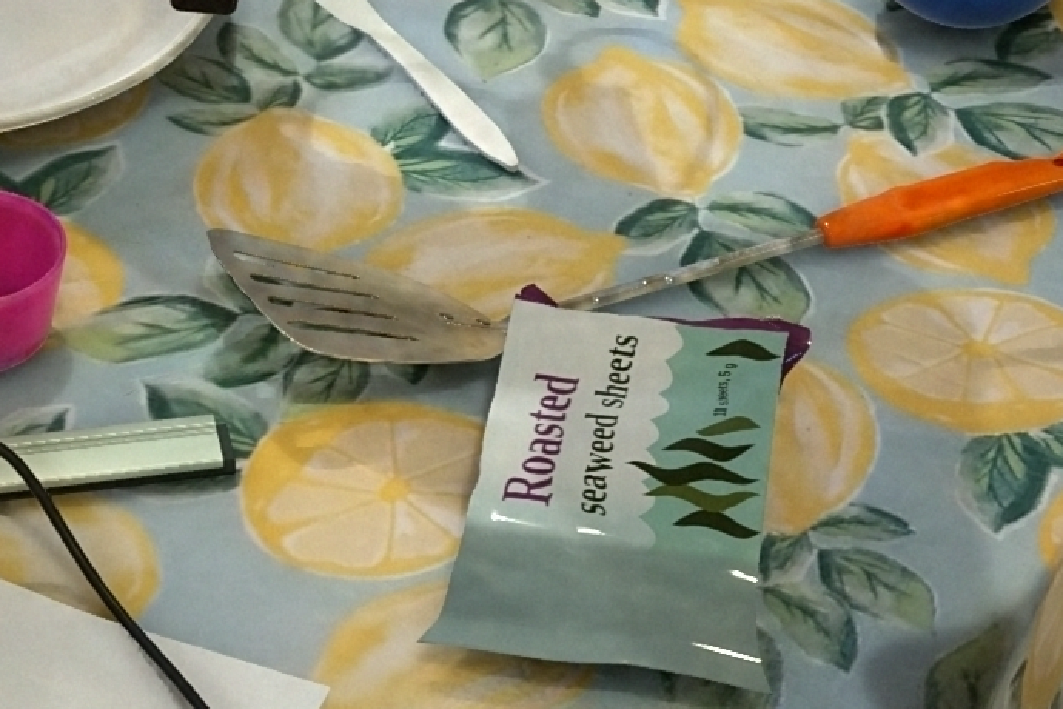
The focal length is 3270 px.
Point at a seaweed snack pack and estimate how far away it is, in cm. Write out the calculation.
Location: (640, 413)
Edges: (481, 461), (765, 503)
Size in the image = sqrt((765 - 481)^2 + (503 - 461)^2) = 287 px
Physical size: about 8.0 cm
Distance from the camera = focal length * physical size / size in the image = 3270 * 8.0 / 287 = 91.1 cm
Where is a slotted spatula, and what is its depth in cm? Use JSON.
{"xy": [398, 295], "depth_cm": 102.0}
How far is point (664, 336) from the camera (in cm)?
96.3
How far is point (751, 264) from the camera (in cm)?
106.2
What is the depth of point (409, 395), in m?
1.00
